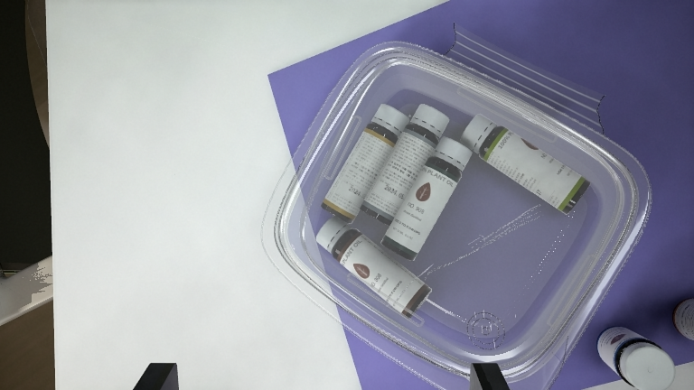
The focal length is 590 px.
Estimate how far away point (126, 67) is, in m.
0.453
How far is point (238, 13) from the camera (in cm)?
43.4
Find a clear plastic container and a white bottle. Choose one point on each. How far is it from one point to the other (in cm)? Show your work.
Clear plastic container: at (512, 192), depth ≈ 31.0 cm
White bottle: at (612, 336), depth ≈ 32.0 cm
Difference in the image plane ≈ 9.6 cm
Depth difference = 32.0 - 31.0 = 1.0 cm
Total distance = sqrt(difference in the image plane^2 + depth difference^2) = sqrt(9.6^2 + 1.0^2) = 9.7 cm
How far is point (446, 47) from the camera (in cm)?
39.0
